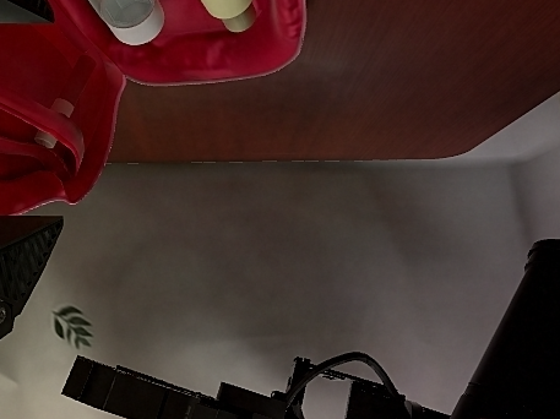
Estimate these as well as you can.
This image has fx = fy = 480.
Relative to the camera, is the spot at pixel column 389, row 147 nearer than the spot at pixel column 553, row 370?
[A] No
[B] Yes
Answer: A
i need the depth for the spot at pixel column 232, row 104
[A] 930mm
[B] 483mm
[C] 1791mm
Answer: B
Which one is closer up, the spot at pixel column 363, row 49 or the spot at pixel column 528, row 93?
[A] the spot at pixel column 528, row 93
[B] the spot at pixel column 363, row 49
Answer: B
